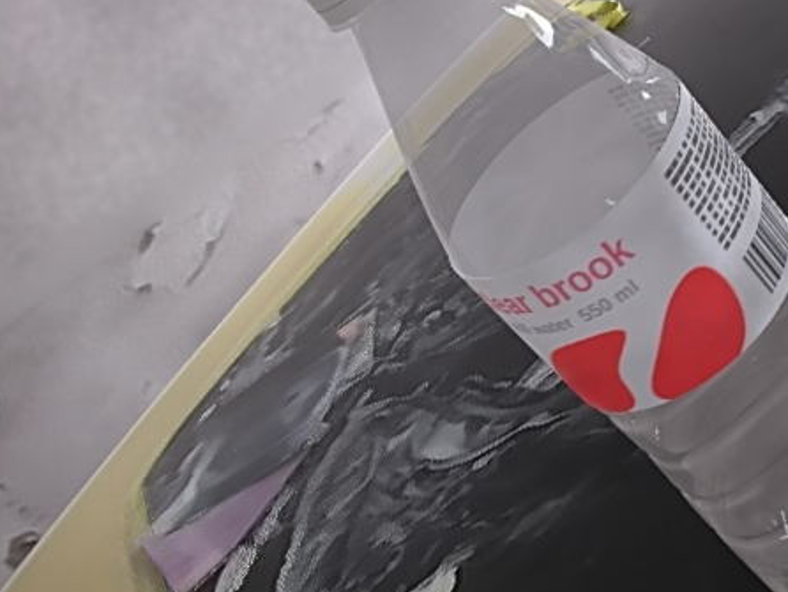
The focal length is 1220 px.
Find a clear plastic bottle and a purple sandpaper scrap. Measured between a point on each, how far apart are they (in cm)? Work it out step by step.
Clear plastic bottle: pixel (741, 361), depth ≈ 27.1 cm
Purple sandpaper scrap: pixel (223, 532), depth ≈ 66.7 cm
Offset across the image ≈ 20.1 cm
Depth offset = 66.7 - 27.1 = 39.6 cm
Total distance = sqrt(offset across the image^2 + depth offset^2) = sqrt(20.1^2 + 39.6^2) = 44.4 cm
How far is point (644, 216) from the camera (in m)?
0.25
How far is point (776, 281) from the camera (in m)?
0.27
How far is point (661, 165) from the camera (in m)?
0.25
